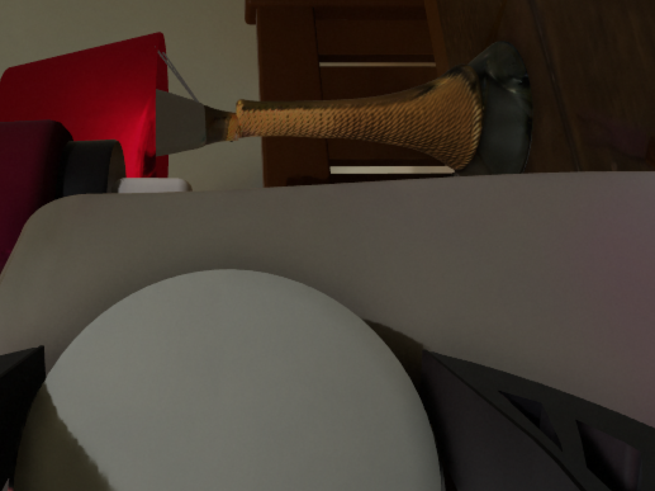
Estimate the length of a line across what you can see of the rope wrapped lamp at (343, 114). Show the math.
Physical span ≈ 28.8 cm
Edges: (205, 121), (533, 106)
Span in the image = sqrt((533 - 205)^2 + (121 - 106)^2) = 328 px
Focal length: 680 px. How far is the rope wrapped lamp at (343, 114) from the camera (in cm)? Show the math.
Distance = focal length * physical span / span in the image = 680 * 28.8 / 328 = 59.7 cm
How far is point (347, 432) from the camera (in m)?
0.100
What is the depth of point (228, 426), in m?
0.099
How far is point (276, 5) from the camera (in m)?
0.926
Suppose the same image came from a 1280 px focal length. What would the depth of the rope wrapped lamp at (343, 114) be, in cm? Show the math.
Distance = focal length * physical span / span in the image = 1280 * 28.8 / 328 = 112.4 cm
